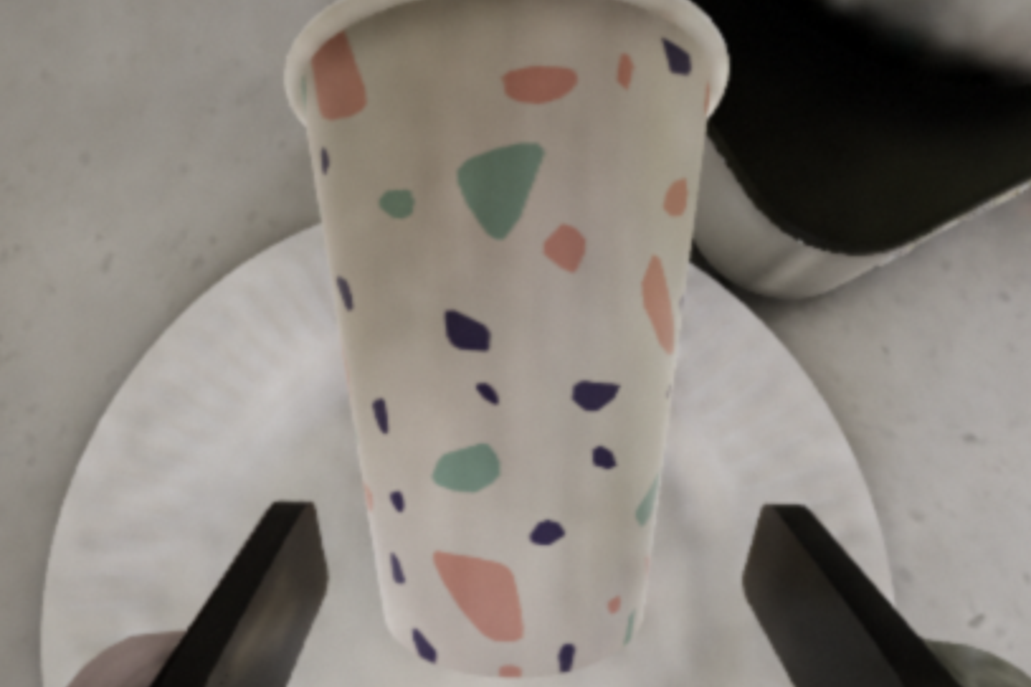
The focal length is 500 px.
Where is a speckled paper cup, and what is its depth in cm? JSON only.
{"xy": [462, 199], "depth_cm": 7.4}
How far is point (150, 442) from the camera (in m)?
0.144
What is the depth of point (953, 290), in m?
0.166
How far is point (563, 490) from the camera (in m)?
0.083
